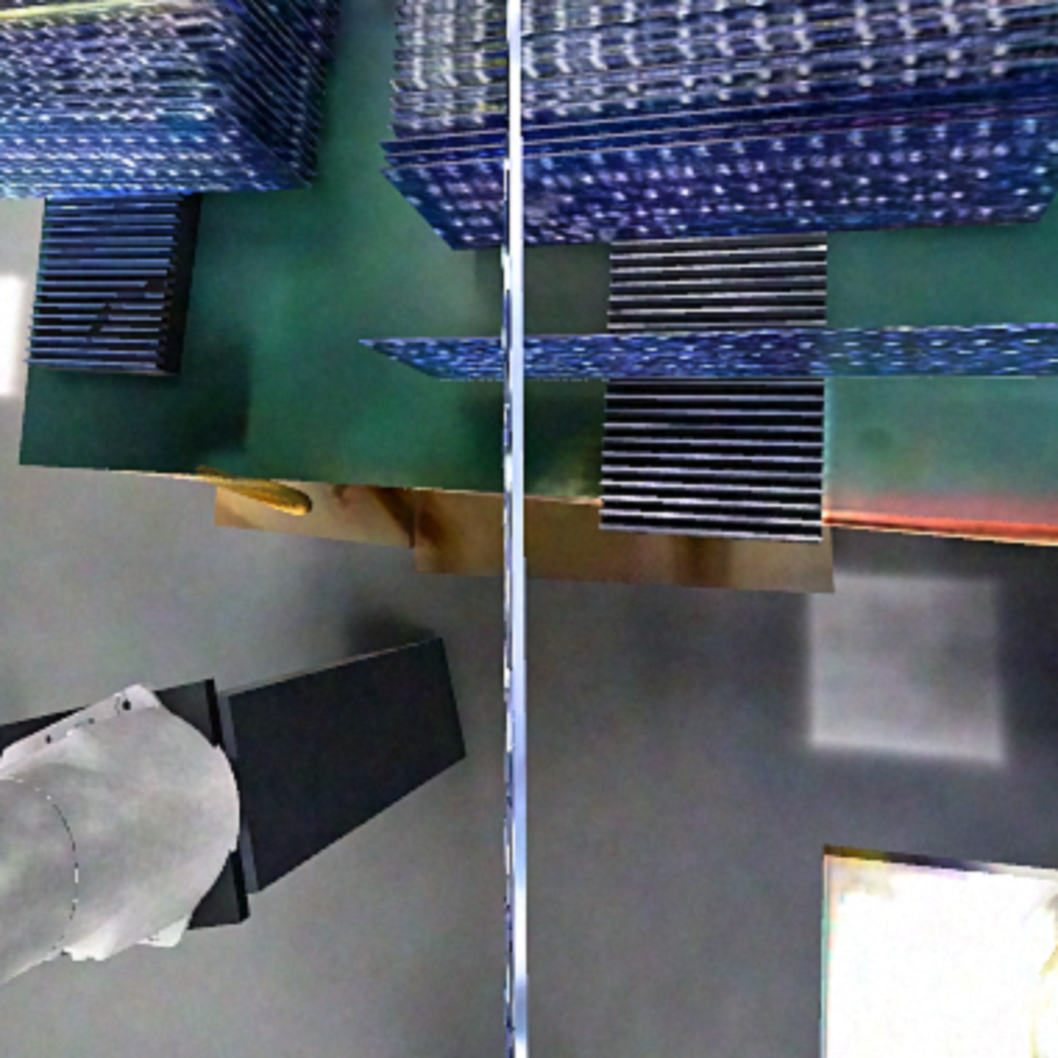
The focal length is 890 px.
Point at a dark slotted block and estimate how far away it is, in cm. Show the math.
Position in the image: (109, 265)
Endpoints: (100, 372), (123, 195)
Span in pixels = √((123 − 100)² + (372 − 195)²) = 178 px
Physical span ≈ 14.9 cm
Depth = focal length × physical span / span in pixels = 890 × 14.9 / 178 = 74.5 cm
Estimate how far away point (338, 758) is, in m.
0.795
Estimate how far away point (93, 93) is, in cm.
60.7
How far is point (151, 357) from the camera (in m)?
0.706
